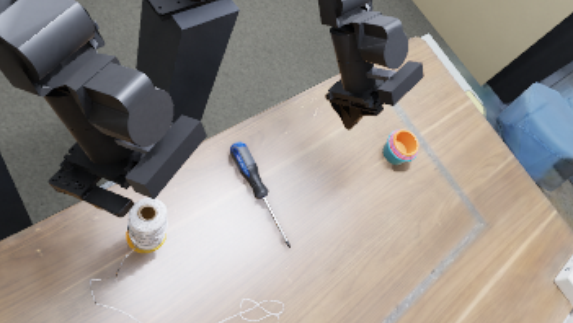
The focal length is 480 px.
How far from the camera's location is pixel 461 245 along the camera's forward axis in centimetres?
100.3

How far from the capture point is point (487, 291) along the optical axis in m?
0.98

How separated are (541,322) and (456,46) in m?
1.79

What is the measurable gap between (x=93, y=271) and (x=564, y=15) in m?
2.03

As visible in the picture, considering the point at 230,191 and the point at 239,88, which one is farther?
the point at 239,88

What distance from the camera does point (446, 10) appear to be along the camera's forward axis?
2394mm

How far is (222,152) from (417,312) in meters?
0.48

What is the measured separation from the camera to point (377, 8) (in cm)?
243.2

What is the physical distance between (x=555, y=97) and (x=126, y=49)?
1849 millimetres

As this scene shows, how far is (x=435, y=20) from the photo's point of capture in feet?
8.14

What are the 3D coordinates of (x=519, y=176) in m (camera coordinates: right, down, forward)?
(0.578, 0.039, 1.126)

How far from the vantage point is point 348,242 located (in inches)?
36.70

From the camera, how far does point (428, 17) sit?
250.7 centimetres

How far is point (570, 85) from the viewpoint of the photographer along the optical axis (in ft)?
6.98

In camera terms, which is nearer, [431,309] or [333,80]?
[431,309]

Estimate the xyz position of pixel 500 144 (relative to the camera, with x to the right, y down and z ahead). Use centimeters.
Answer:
(53.9, -4.2, 114.8)

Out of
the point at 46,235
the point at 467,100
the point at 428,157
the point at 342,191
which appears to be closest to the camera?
the point at 46,235

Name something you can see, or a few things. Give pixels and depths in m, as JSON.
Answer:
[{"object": "light blue container", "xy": [541, 128], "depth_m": 1.945}]
